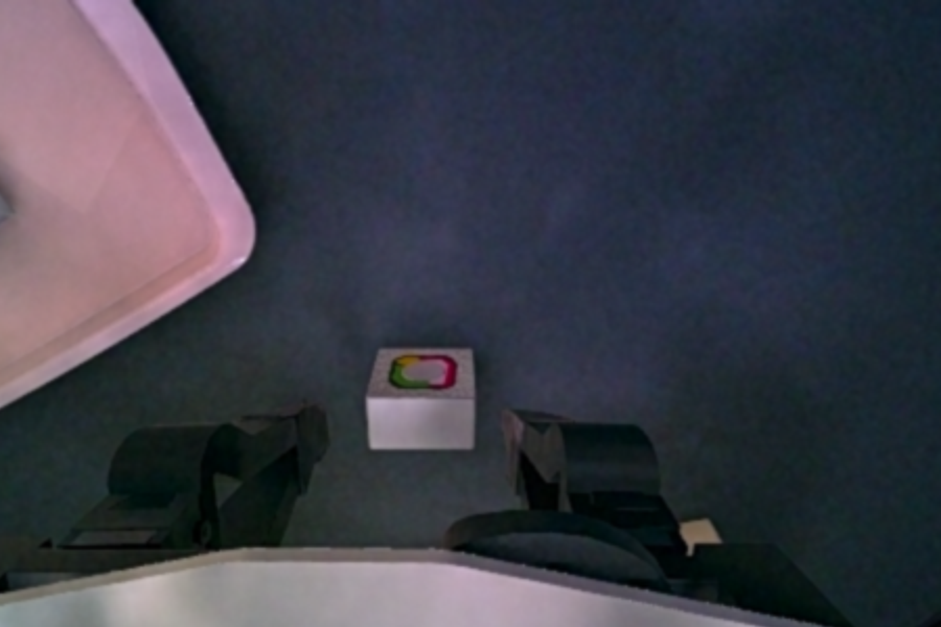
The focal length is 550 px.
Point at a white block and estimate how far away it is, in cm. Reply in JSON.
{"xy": [427, 379], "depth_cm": 19.7}
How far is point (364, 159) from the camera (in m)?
0.190
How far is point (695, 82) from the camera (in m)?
0.180
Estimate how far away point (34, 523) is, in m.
0.259
